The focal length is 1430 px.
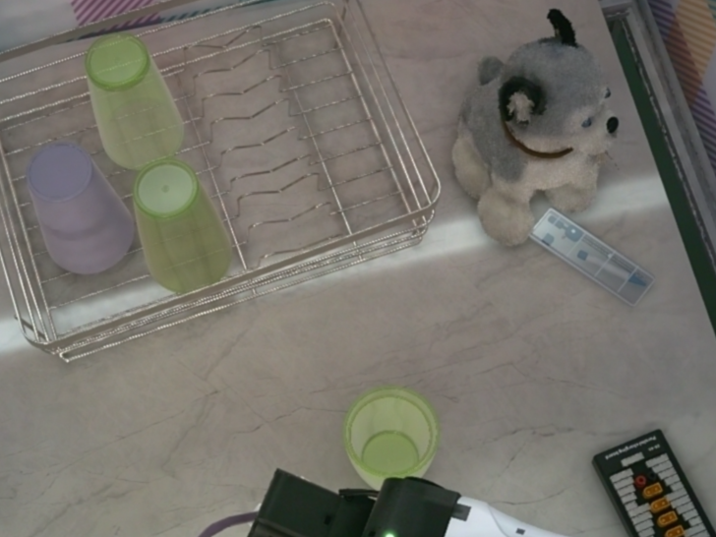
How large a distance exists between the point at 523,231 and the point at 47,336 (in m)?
0.46

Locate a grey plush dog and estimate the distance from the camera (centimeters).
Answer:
[518, 111], 124.3 centimeters

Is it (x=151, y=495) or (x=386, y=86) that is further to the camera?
(x=386, y=86)

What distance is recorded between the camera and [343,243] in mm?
1301

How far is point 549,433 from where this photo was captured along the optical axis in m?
1.33

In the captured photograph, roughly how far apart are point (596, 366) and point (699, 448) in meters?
0.12

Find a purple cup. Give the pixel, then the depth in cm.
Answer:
[65, 203], 127.2 cm

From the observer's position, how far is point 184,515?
1.30 m

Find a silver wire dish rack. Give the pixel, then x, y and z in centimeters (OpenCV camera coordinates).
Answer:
(98, 26), at (-25.5, -23.8, 140.6)

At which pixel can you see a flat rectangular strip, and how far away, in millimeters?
(583,255), 1392 millimeters

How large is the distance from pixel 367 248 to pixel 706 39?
40.8 cm

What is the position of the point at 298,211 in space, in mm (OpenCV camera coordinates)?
(-60, -57, 1434)

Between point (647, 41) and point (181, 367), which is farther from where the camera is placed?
point (647, 41)

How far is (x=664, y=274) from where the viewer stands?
4.581 feet

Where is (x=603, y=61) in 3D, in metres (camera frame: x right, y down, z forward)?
(0.255, -0.216, 1.500)

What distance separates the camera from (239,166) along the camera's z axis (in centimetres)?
145.7

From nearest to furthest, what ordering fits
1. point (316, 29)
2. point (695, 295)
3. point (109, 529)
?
1. point (109, 529)
2. point (695, 295)
3. point (316, 29)

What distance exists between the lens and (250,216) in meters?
1.43

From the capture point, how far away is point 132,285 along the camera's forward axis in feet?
4.61

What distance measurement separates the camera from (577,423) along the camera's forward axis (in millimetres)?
1335

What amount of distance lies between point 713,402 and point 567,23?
0.38m

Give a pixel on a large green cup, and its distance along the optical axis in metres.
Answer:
(136,81), 1.306 metres

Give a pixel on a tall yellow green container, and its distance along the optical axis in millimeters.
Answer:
[176, 264], 1311 millimeters
